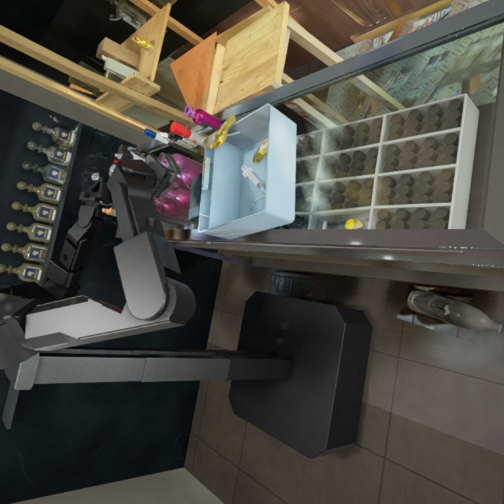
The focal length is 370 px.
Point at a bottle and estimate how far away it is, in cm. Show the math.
Pixel: (450, 308)
Edges: (445, 322), (453, 299)
Apparent size = sqrt((453 - 445)^2 + (322 - 299)^2) = 24 px
Physical size: about 8.8 cm
Depth = focal length * physical size / apparent size = 370 * 8.8 / 24 = 135.7 cm
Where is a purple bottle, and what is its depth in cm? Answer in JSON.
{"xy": [215, 124], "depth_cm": 117.8}
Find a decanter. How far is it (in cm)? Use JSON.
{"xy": [48, 212], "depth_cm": 170.7}
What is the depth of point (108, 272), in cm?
201.6
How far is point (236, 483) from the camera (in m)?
2.029
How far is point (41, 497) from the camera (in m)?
1.841
